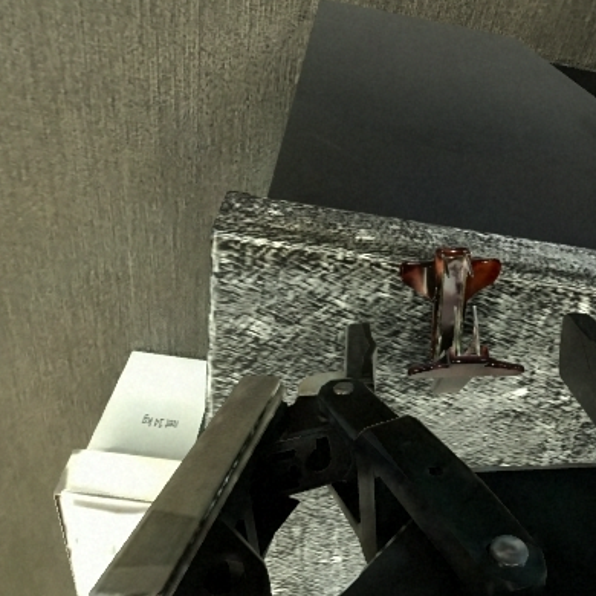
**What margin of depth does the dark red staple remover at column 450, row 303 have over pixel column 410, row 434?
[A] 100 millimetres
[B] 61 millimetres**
[A] 100 millimetres

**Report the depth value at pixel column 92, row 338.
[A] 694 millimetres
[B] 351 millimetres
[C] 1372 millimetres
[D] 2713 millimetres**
[C] 1372 millimetres

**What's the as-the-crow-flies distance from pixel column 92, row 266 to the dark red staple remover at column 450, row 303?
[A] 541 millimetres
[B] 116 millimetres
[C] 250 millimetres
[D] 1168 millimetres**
[D] 1168 millimetres

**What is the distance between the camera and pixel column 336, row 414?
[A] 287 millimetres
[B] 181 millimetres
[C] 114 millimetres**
[C] 114 millimetres

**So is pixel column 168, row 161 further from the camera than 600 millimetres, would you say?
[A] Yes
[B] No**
[A] Yes

